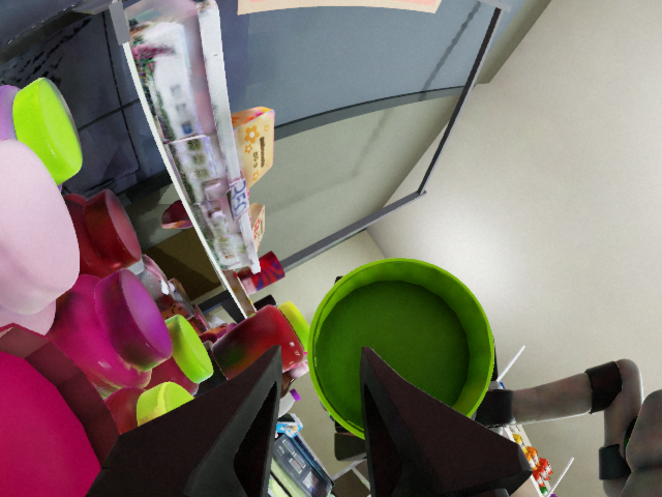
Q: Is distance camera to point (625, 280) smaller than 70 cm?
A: No.
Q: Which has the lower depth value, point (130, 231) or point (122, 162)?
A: point (130, 231)
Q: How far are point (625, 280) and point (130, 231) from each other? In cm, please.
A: 189.4
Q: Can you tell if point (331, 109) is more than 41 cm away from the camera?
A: Yes.
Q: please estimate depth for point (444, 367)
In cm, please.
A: 13.3
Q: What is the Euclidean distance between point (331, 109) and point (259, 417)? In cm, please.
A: 83.4
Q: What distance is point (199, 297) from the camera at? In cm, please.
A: 94.0
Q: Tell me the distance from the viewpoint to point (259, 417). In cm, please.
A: 8.7
